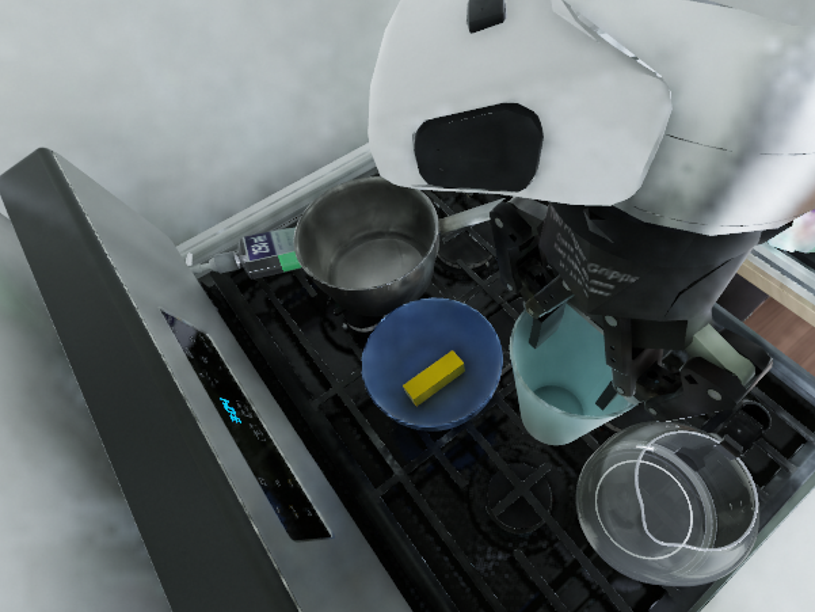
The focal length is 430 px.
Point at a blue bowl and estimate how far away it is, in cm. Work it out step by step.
Position in the image: (433, 322)
Edges: (370, 332), (493, 394)
Size in the image = √((493 - 370)² + (394 - 332)²) = 138 px
Real size ≈ 16.9 cm
Distance from the camera = focal length · real size / size in the image = 430 · 16.9 / 138 = 52.7 cm
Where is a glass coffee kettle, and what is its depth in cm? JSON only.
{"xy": [662, 514], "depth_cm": 48.2}
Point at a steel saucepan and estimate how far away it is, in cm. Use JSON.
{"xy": [361, 259], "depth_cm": 66.9}
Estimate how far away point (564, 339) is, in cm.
32.9
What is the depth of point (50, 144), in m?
0.526
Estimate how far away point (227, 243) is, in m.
0.748
